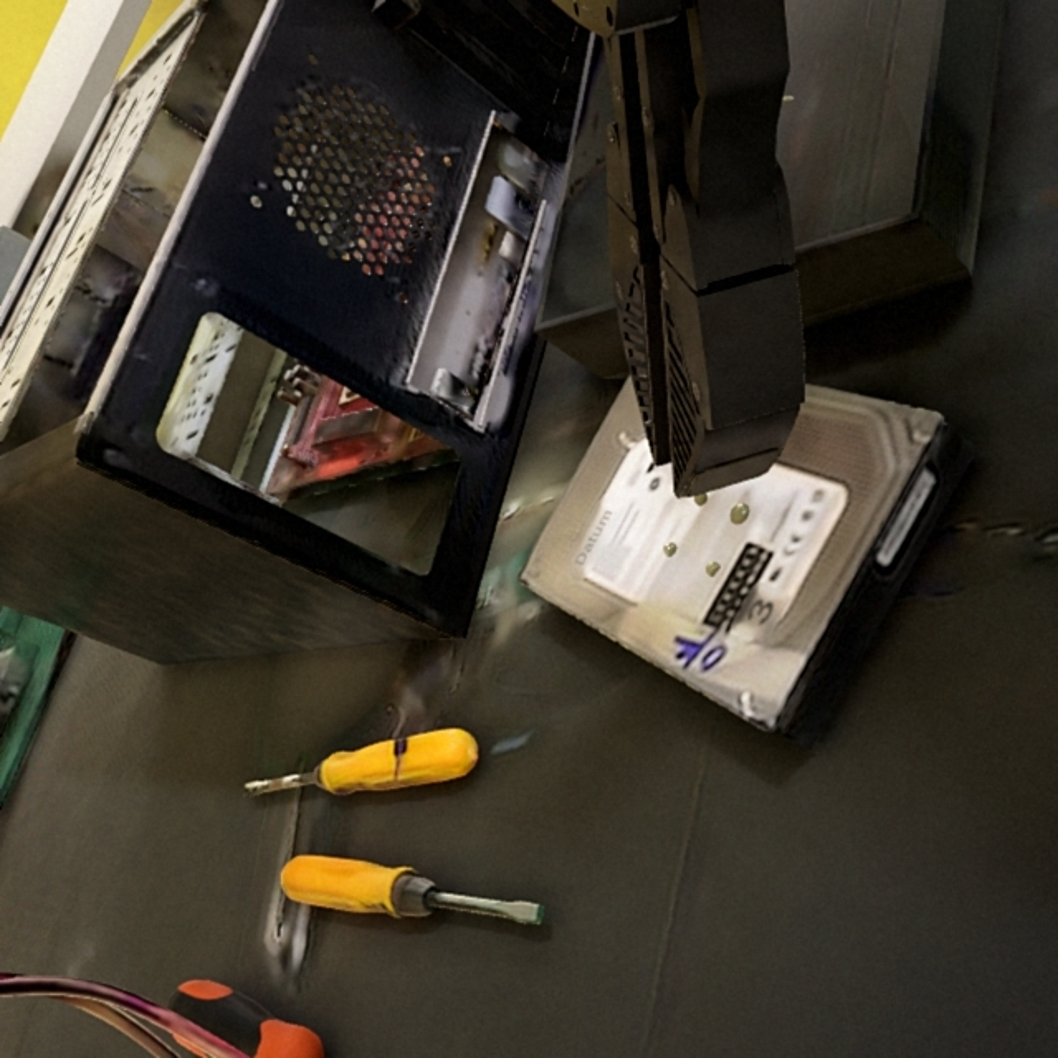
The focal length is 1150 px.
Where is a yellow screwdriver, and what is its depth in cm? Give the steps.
Position in the image: (334, 883)
Edge pixels: (409, 917), (415, 871)
Span in the image = √((415 − 409)² + (917 − 871)²) = 46 px
True span ≈ 1.7 cm
Distance = focal length × true span ÷ span in the image = 1150 × 1.7 ÷ 46 = 42.5 cm
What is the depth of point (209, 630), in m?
0.584
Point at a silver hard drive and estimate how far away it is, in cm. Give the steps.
Position in the image: (837, 465)
Edge pixels: (661, 669), (817, 385)
Span in the image = √((817 − 661)² + (669 − 385)²) = 324 px
True span ≈ 9.9 cm
Distance = focal length × true span ÷ span in the image = 1150 × 9.9 ÷ 324 = 35.1 cm
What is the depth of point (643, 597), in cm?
36.9
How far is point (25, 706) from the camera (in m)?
0.854
